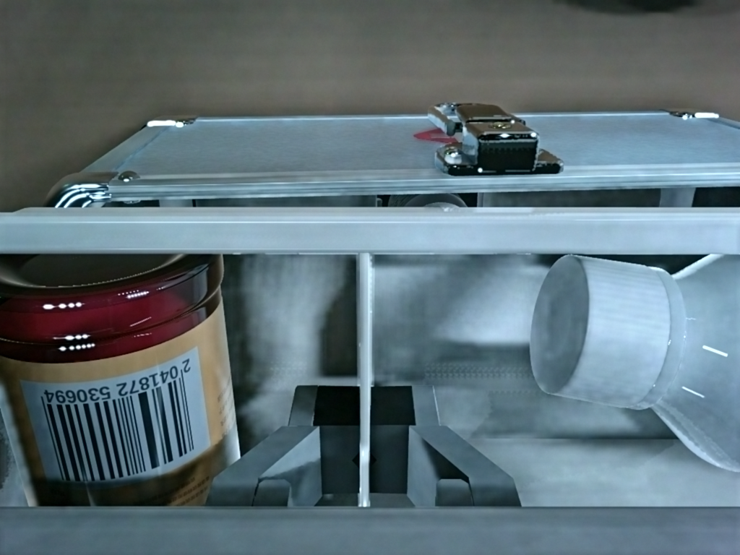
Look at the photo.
### Camera distance of pixel (x=685, y=129)? Roughly is fine. Write numbers in words.
Nine inches.

### Camera distance of pixel (x=348, y=537)? Roughly is fine. Write numbers in words.
Three inches.

### Camera distance of pixel (x=669, y=64)? Roughly is fine. Write numbers in words.
Eleven inches.

### Camera distance of pixel (x=649, y=201)? Roughly is fine. Write numbers in words.
Ten inches.

### Camera distance of pixel (x=378, y=139)? Roughly is fine. Write numbers in words.
Nine inches.

### Camera distance of pixel (x=358, y=528)? Roughly is fine. Write numbers in words.
Three inches.

